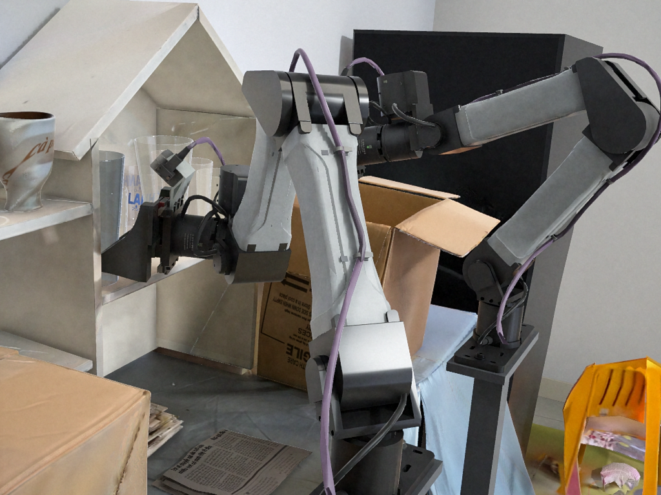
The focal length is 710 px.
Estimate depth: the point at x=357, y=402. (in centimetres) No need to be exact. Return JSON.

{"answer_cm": 59}

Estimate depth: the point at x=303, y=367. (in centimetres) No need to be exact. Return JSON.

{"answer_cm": 129}

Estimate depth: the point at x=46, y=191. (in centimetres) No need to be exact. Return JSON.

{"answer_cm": 88}

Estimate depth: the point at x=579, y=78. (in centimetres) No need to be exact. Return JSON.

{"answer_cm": 86}

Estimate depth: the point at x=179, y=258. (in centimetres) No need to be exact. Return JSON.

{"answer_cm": 107}

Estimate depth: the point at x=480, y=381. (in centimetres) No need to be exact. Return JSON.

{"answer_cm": 102}

